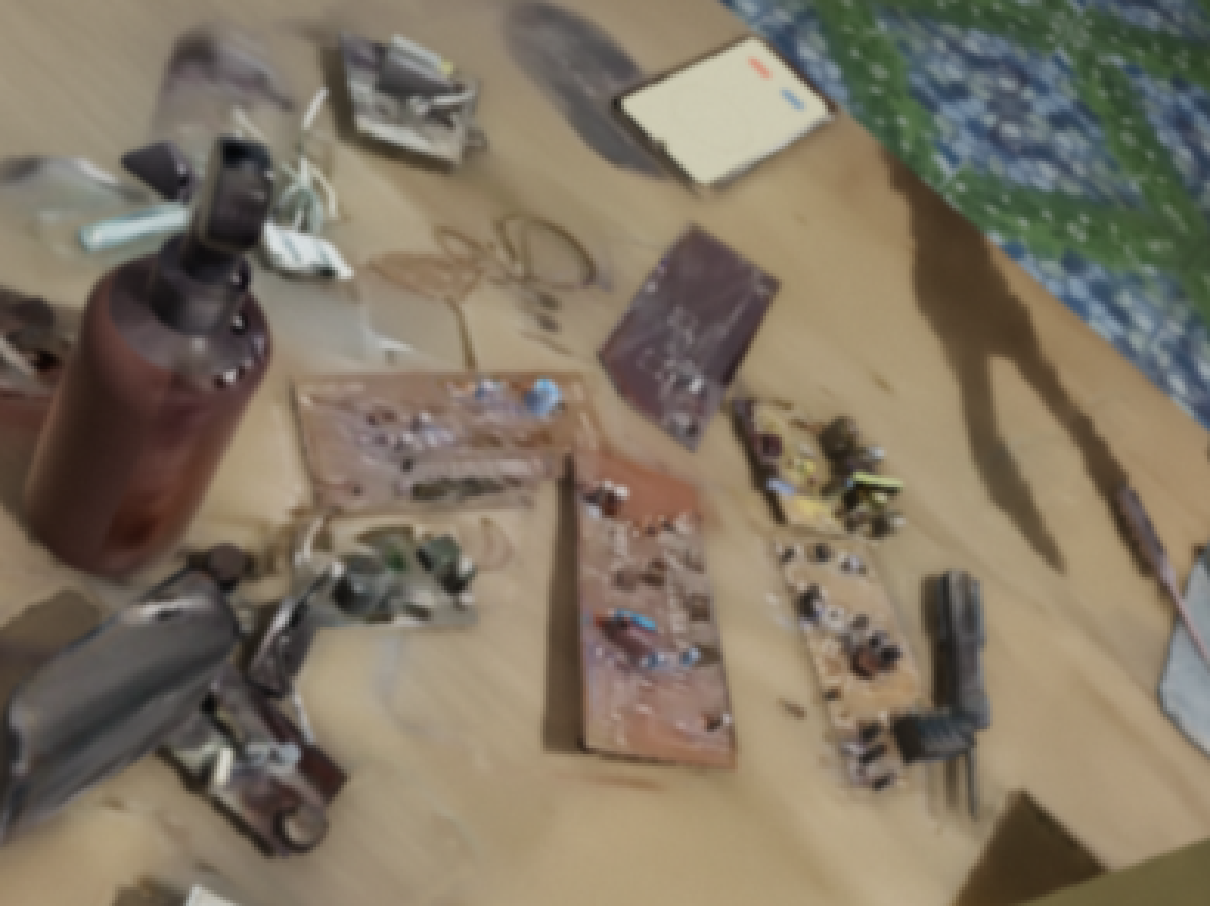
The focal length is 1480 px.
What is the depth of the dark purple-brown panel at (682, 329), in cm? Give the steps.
Real span ≈ 6.4 cm
Edges: (635, 297), (738, 368)
Apparent span = √((738 - 635)² + (368 - 297)²) = 125 px
Distance from the camera = focal length × real span / apparent span = 1480 × 6.4 / 125 = 75.8 cm
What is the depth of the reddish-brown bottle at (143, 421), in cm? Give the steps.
Real span ≈ 5.9 cm
Edges: (58, 387), (226, 455)
Apparent span = √((226 - 58)² + (455 - 387)²) = 181 px
Distance from the camera = focal length × real span / apparent span = 1480 × 5.9 / 181 = 48.2 cm
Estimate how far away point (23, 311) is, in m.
0.585
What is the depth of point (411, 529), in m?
0.614
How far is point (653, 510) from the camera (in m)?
0.674
